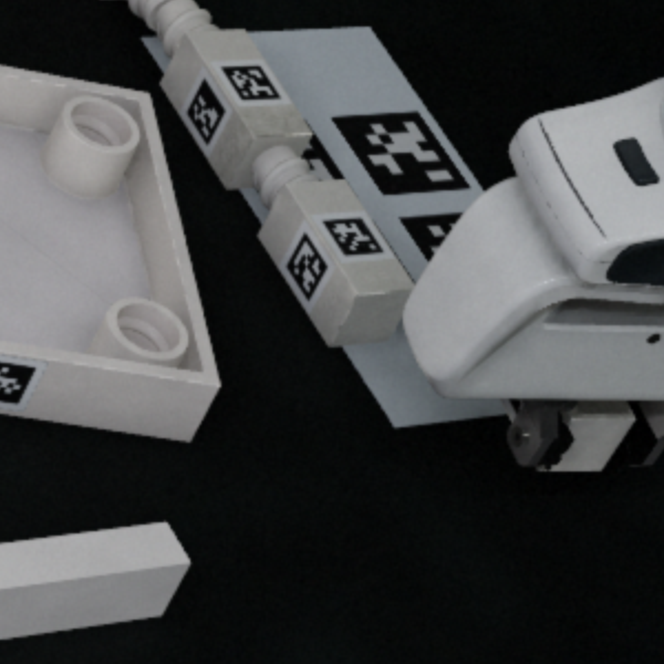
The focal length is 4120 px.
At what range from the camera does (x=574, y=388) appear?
4.812ft

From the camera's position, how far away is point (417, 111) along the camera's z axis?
1.744 metres

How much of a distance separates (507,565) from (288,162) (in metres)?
0.194

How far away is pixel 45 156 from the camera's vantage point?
5.261ft

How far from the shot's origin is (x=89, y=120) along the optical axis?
5.288 feet

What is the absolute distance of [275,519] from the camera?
59.95 inches

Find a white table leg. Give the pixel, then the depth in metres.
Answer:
(244,122), 1.639 metres

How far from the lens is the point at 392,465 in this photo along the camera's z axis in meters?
1.572

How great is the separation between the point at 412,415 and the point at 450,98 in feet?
0.696

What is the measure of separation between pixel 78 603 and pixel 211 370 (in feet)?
0.426

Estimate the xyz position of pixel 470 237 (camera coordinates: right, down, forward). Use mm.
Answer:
(48, -33, 1426)

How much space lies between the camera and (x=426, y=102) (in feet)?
5.749

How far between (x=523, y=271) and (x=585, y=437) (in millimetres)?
133

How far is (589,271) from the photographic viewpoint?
1391 millimetres

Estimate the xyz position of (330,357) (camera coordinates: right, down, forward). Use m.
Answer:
(0.000, 0.010, 1.604)

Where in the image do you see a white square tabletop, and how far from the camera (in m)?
(65, 293), 1.557 m
